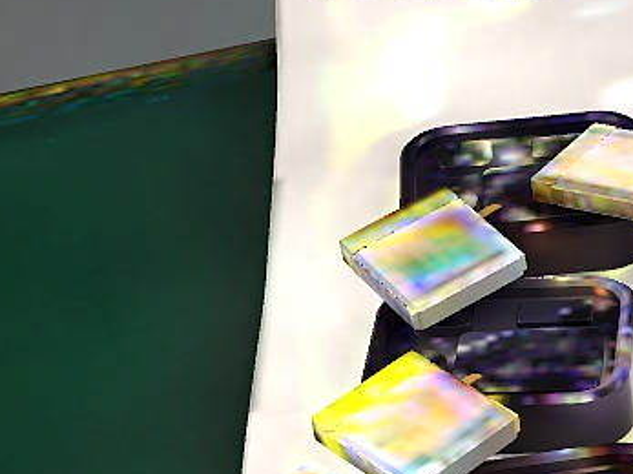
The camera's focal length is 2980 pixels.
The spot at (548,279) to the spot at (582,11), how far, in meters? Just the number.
0.116

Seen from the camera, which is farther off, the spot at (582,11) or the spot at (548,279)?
spot at (582,11)

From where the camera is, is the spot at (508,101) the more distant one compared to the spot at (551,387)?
yes

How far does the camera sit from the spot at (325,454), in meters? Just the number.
0.544

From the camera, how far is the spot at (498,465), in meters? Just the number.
0.513

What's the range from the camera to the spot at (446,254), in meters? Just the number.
0.555

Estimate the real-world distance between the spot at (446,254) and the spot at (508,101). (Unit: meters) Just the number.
0.086

